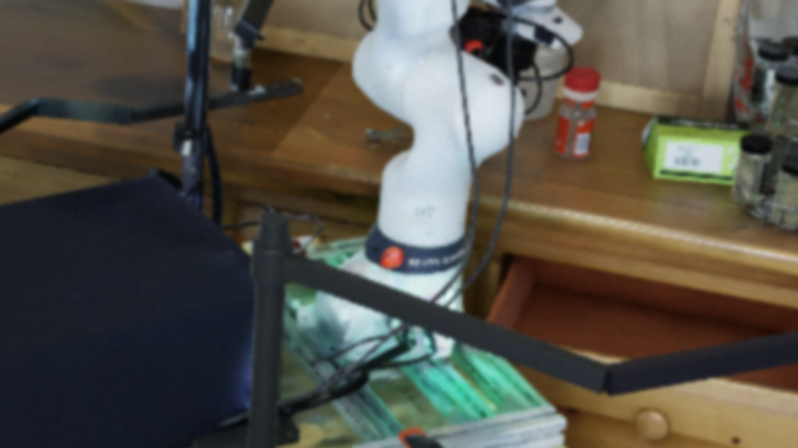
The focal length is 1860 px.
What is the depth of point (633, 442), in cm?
253.3
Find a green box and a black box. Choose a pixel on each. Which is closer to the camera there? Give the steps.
Green box: pixel (665, 134), depth ≈ 270.0 cm
Black box: pixel (49, 357), depth ≈ 210.9 cm
Comparison: 210.9 < 270.0
Closer to the camera: black box
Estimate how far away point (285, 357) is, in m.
2.462
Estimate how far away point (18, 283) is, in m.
2.231
